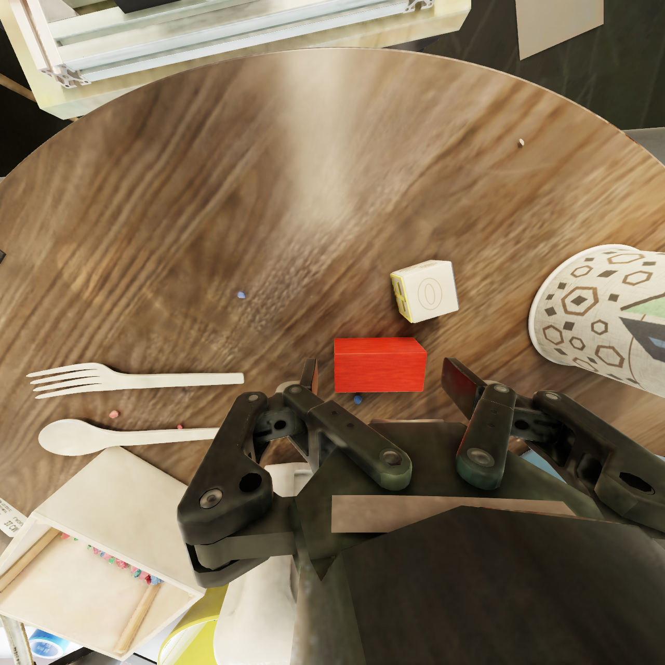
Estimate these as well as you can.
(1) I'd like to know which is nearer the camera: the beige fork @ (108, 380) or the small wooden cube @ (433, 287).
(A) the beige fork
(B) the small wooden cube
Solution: (B) the small wooden cube
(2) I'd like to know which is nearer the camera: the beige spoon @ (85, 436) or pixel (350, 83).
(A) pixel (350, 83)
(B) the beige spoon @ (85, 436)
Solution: (A) pixel (350, 83)
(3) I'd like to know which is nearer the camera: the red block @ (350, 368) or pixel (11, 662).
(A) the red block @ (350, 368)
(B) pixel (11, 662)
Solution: (A) the red block @ (350, 368)
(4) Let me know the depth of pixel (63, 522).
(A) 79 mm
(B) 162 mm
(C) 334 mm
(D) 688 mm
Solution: (B) 162 mm
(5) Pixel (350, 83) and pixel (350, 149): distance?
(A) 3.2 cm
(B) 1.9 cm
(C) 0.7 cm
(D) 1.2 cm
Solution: (A) 3.2 cm
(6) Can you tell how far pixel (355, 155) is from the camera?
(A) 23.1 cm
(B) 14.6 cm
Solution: (B) 14.6 cm
